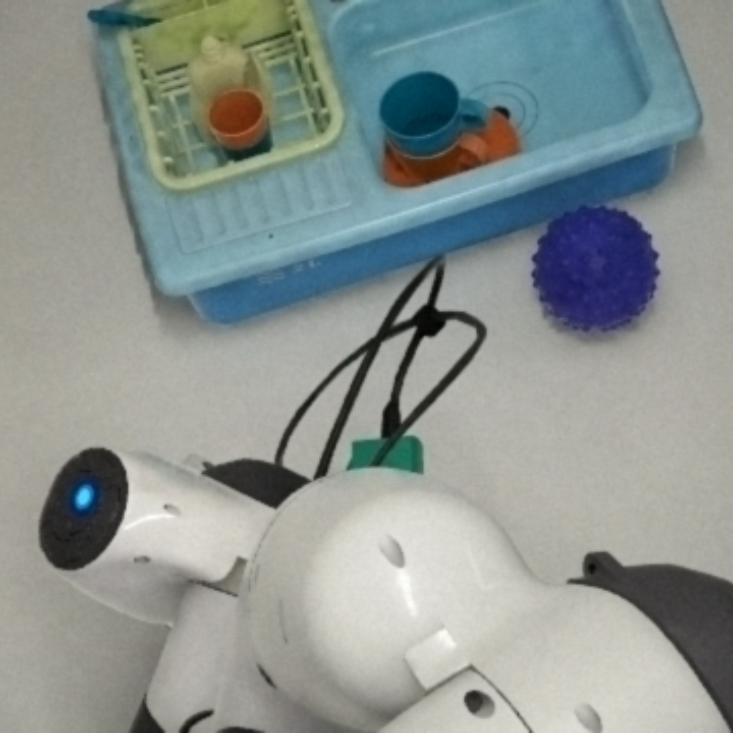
measured depth of the purple ball: 1.7m
dist the yellow green dish basket at (182,23) to the blue cup at (434,96): 0.2m
sensor-to-blue cup at (434,96) distance: 1.8m
